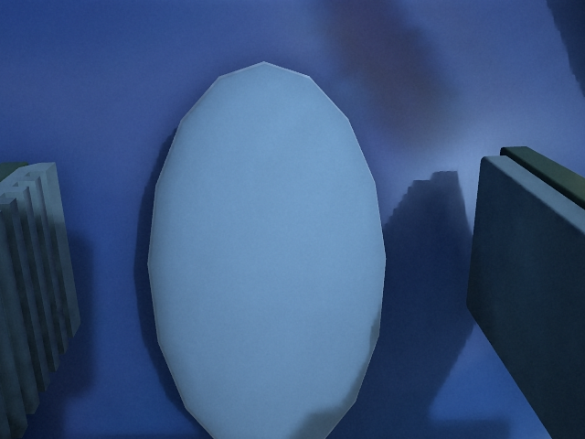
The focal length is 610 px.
the point at 443,345 camera depth: 94 millimeters
the point at 553,134 depth estimate: 97 millimeters
the point at 158,69 depth value: 93 millimeters
